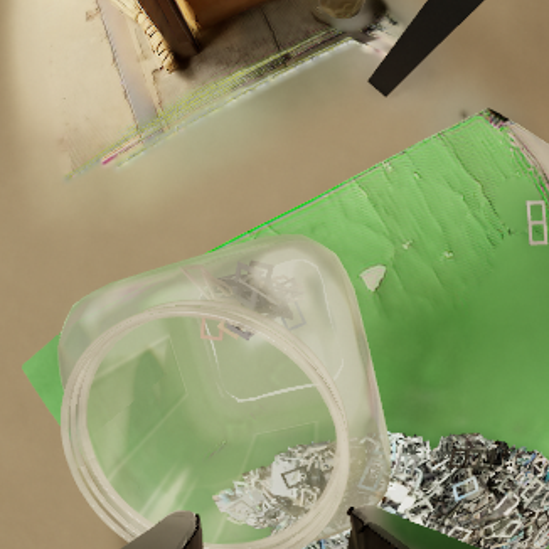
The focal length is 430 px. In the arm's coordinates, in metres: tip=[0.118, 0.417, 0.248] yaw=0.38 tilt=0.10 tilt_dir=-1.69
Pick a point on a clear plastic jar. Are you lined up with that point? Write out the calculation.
Clear plastic jar: at (297, 371)
Going straight down, the gripper lands at: (271, 302)
Error right in the picture ≈ 0.017 m
Error up in the picture ≈ -0.046 m
Picture right, in the arm's axes = (cos(yaw), sin(yaw)) = (cos(0.38), sin(0.38)) = (0.929, 0.371)
Picture up, in the arm's axes = (-sin(yaw), cos(yaw)) = (-0.371, 0.929)
Move = error right × picture right + error up × picture up = 0.017 × (0.929, 0.371) + (-0.046) × (-0.371, 0.929) = (0.033, -0.036) m
New position = tip + move = (0.118, 0.417) + (0.033, -0.036) = (0.151, 0.381) m
Length of the move = √(0.033² + (-0.036)²) = 0.049 m
Lined up (within 0.02 m)? 0.049 ≥ 0.02, so no
